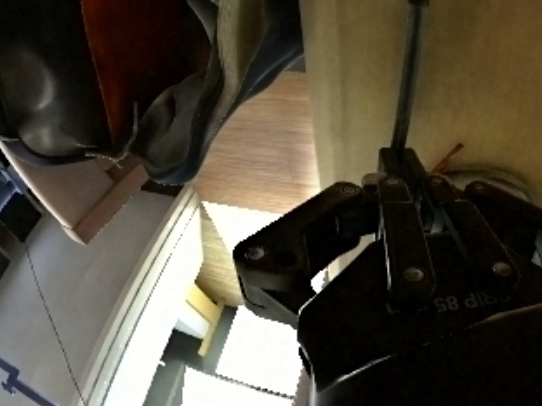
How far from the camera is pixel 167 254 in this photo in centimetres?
162.3

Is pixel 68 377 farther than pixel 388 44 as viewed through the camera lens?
Yes

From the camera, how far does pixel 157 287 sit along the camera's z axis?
1.566 m

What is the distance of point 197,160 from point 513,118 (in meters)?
0.195

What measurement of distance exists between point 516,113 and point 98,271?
1.774 metres

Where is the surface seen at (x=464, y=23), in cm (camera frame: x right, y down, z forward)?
(9.8, -9.2, 11.6)

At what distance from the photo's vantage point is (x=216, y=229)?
2079 millimetres

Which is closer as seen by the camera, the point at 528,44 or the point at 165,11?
the point at 528,44

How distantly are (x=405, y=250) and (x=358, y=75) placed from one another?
0.414 ft

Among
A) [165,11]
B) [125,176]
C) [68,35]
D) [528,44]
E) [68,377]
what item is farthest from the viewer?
[68,377]

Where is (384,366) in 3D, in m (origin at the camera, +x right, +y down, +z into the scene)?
(0.016, 0.027, 0.042)

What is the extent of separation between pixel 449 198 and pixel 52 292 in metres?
1.938

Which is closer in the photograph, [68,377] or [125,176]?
[125,176]

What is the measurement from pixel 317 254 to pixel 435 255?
0.139 feet

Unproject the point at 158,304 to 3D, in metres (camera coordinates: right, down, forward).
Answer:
(-0.669, 0.603, 1.682)

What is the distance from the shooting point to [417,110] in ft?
0.551

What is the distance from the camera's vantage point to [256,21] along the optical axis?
11.0 centimetres

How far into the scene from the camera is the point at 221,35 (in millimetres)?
96

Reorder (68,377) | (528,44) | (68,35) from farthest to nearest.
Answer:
(68,377) > (68,35) > (528,44)

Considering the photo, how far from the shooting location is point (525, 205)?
3.49 inches

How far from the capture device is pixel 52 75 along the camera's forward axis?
0.183 meters

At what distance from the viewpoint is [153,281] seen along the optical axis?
5.006 ft

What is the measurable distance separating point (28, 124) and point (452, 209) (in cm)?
29.4
